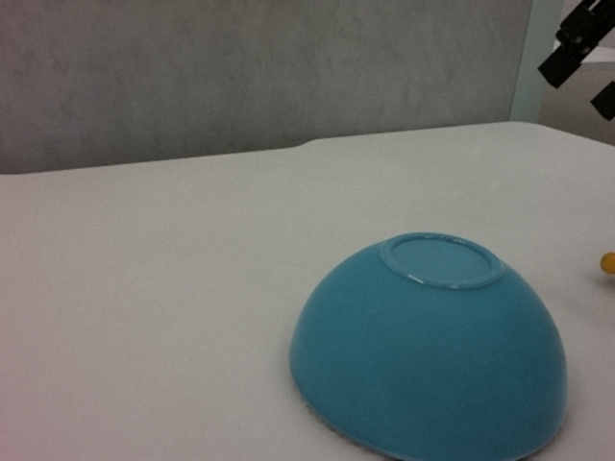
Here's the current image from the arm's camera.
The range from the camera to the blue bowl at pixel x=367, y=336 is 25.8 cm.
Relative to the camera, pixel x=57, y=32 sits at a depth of 56.4 cm.
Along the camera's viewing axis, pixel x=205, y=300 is 36.5 cm out.
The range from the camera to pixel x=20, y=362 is 29.9 cm.
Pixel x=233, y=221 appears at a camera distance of 48.3 cm.
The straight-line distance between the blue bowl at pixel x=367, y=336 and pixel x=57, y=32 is 47.7 cm.
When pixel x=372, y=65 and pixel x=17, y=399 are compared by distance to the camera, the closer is pixel x=17, y=399.
